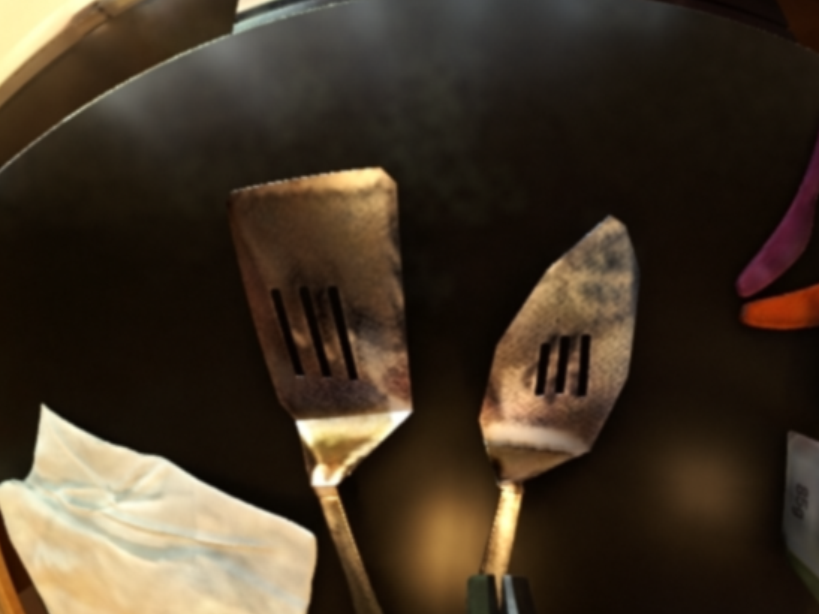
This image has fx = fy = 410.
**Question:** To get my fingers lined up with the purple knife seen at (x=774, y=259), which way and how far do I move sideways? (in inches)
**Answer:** About 5.9 in right, I think.

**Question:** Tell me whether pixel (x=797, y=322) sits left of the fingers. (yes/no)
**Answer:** no

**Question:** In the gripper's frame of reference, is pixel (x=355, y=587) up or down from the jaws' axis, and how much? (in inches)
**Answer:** Shift 1.8 in down.

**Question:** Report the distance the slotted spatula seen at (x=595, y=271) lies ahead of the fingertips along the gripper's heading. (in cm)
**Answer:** Looks like 5.2 cm.

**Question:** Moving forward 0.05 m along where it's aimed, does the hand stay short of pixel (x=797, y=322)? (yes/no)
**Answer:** yes

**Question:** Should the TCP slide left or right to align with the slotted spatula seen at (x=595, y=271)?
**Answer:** Right, no doubt.

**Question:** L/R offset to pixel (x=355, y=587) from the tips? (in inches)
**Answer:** From here, 2.2 in left.

